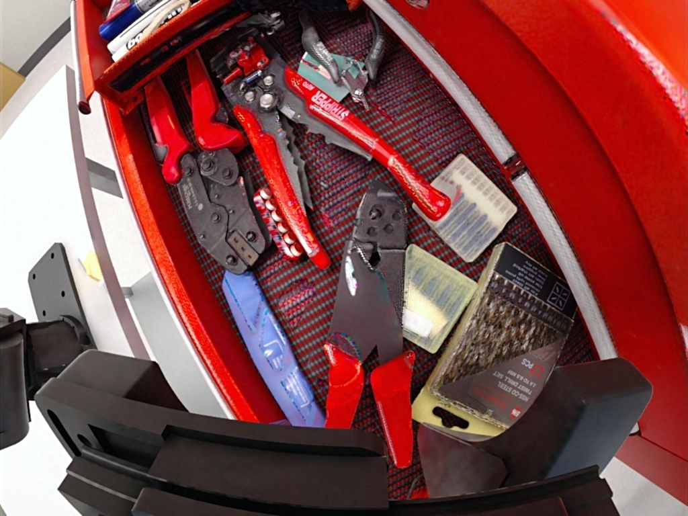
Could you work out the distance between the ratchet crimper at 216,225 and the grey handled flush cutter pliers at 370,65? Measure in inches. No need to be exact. 6 inches
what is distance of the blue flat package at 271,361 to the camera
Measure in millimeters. 202 millimeters
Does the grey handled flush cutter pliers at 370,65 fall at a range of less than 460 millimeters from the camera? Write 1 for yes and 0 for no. 1
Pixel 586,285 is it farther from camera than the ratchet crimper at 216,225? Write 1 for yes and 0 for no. 0
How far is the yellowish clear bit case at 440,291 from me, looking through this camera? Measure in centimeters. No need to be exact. 19 centimeters
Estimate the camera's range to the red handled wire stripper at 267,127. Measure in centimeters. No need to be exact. 21 centimeters
